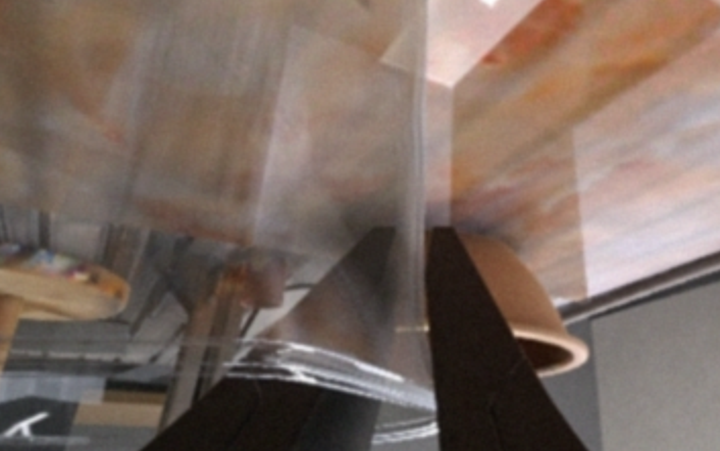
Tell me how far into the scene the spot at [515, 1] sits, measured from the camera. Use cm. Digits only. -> 18.5
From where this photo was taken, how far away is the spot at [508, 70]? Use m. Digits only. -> 0.219
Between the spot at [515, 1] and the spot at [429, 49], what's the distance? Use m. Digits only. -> 0.039
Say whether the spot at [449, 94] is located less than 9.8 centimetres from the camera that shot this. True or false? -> False
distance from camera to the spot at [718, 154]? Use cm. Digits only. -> 25.9
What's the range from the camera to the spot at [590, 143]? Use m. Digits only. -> 0.262
